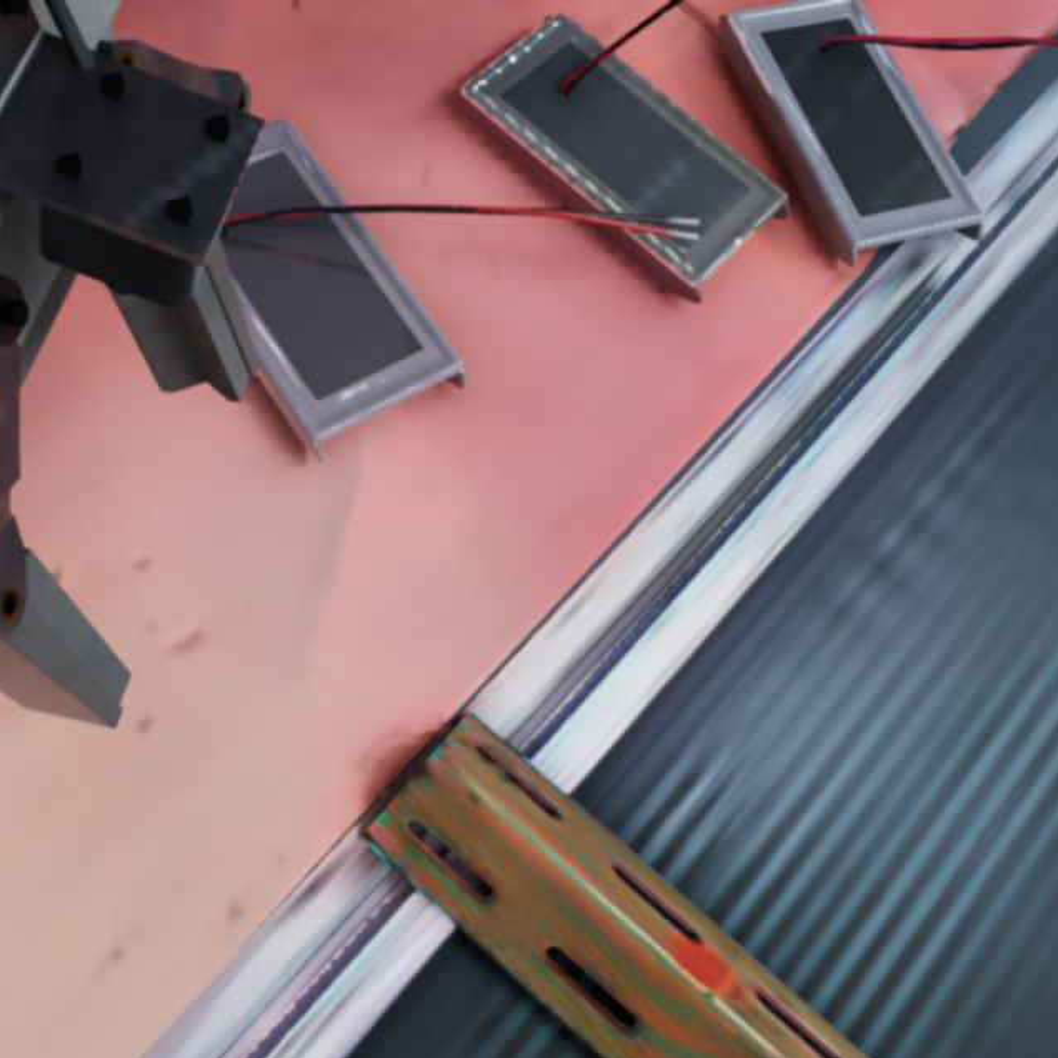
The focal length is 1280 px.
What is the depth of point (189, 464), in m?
0.397
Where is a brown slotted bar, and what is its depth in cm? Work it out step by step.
Position in the image: (555, 877)
Opposite edges: (558, 1018), (674, 886)
Apparent size = sqrt((674 - 558)^2 + (1018 - 886)^2) = 176 px
Actual size: about 5.0 cm
Depth = focal length * actual size / apparent size = 1280 * 5.0 / 176 = 36.4 cm
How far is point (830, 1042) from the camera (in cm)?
35.2
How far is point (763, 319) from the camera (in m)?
0.453
